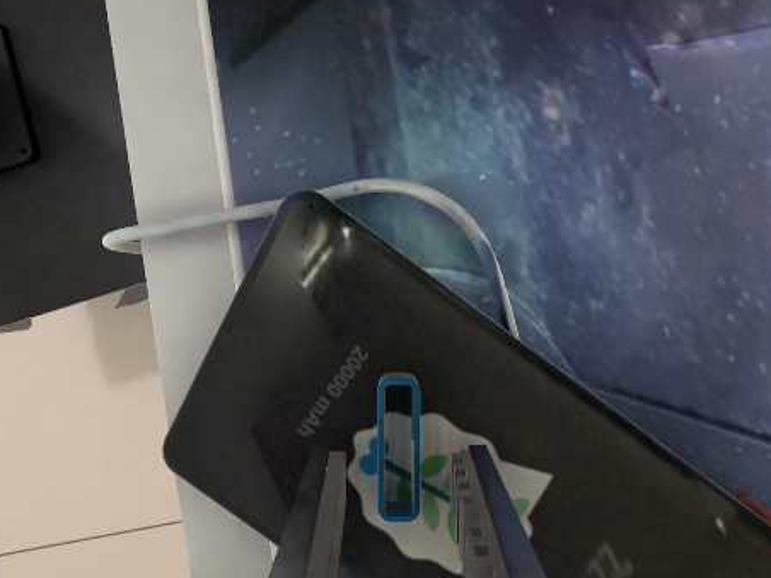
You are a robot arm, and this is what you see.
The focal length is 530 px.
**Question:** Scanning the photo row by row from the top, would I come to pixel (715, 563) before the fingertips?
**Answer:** No.

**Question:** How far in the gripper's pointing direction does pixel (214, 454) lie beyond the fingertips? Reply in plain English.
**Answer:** The gripper's remaining advance to be level with pixel (214, 454) is 1.8 cm.

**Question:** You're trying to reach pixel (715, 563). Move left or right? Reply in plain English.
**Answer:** Relative to the end effector, pixel (715, 563) falls on the right.

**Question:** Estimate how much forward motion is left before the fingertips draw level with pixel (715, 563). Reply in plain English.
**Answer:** Along the gripper's pointing direction, pixel (715, 563) lies ahead of the fingertips by 1.1 cm.

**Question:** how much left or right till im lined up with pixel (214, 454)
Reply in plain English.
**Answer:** The arm's lateral step to align the jaws with pixel (214, 454) is 4.3 cm left.

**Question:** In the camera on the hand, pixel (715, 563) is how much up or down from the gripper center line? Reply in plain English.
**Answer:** The tool-frame vertical offset from the gripper line to pixel (715, 563) comes out to 2.9 cm down.

